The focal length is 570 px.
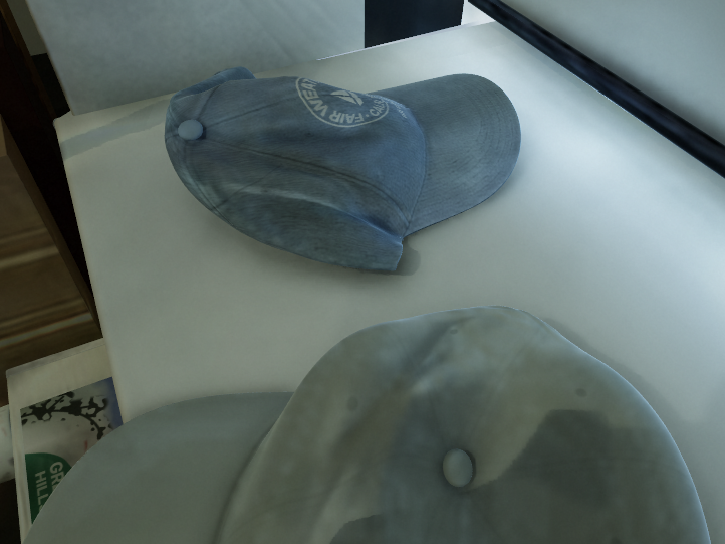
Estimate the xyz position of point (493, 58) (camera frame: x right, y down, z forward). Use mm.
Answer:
(124, -201, 541)

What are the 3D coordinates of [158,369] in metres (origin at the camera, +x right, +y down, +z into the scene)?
(-0.108, 0.052, 0.306)

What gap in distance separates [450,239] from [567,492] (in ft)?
0.620

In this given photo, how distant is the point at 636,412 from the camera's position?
23.7cm

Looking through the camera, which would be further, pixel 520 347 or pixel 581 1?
pixel 581 1

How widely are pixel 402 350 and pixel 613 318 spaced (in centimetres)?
16.0

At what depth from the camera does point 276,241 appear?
0.337 metres

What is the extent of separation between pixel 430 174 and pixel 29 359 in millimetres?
829

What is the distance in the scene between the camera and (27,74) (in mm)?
866

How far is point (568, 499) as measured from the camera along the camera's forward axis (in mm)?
216

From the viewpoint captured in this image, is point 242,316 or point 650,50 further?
point 650,50

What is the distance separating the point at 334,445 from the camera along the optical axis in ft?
0.685

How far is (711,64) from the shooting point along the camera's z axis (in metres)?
0.359

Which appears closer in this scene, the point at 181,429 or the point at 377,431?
the point at 377,431

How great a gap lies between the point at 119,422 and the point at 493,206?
341 mm

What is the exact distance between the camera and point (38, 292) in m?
0.859

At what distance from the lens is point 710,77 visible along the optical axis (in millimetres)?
362

